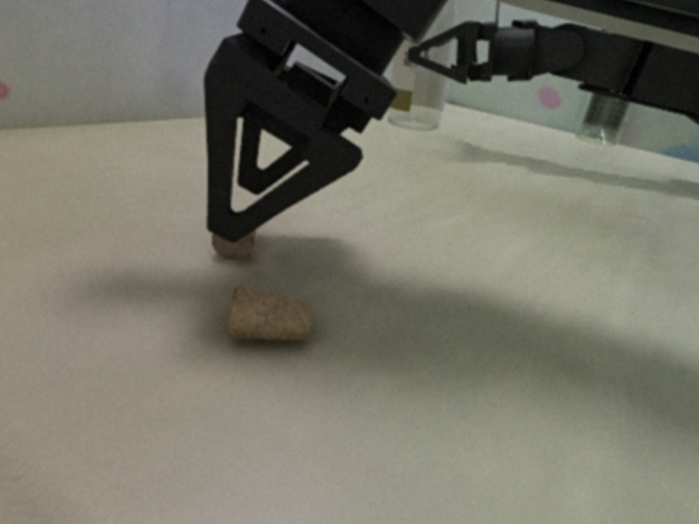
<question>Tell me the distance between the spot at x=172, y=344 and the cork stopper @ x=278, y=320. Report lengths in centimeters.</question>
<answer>4.4 centimetres.</answer>
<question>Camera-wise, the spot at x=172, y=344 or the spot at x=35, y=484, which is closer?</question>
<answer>The spot at x=35, y=484.</answer>
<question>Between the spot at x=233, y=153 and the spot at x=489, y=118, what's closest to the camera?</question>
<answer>The spot at x=233, y=153.</answer>
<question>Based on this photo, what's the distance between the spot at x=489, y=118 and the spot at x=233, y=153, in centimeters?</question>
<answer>83.4 centimetres.</answer>
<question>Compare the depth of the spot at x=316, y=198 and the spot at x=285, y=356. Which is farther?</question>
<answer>The spot at x=316, y=198.</answer>
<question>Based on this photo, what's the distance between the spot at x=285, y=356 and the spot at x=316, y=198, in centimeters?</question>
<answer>19.2 centimetres.</answer>
